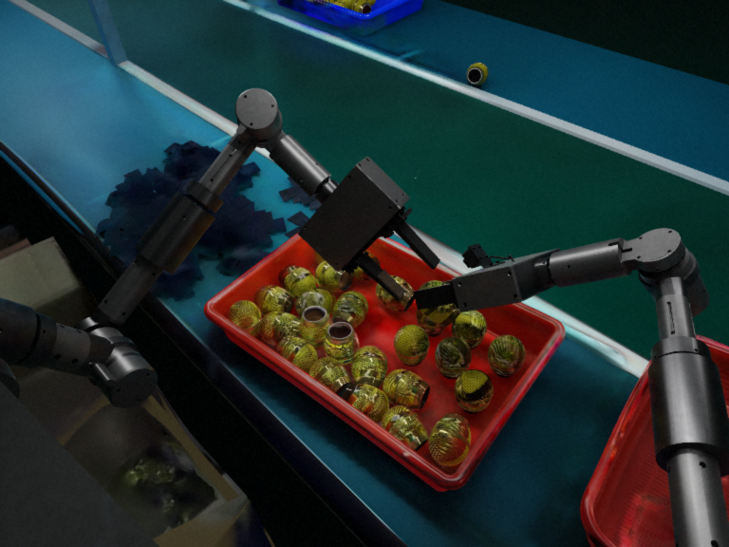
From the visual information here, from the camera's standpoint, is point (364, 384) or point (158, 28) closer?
point (364, 384)

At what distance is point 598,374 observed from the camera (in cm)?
85.6

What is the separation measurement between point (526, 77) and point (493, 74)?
88 millimetres

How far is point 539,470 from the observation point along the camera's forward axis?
2.486 feet

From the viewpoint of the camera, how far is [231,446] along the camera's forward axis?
161.7 centimetres

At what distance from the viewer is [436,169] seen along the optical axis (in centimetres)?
124.4

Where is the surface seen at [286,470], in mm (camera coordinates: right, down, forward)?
(-215, 541, 1558)

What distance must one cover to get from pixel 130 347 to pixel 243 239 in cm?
42.5

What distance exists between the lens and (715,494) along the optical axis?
43.7cm

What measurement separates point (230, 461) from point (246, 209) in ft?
2.59

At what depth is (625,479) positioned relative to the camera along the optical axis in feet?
2.42

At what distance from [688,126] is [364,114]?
75.6 cm

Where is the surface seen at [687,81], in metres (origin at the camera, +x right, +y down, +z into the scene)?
(0.825, -0.490, 1.448)

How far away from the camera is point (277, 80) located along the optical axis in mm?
1578

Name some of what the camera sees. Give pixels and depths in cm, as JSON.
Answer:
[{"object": "patterned barrel-shaped container", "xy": [399, 386], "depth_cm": 79.8}]

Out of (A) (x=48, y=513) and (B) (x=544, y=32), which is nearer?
(A) (x=48, y=513)

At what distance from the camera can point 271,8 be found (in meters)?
1.95

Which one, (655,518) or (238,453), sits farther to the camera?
(238,453)
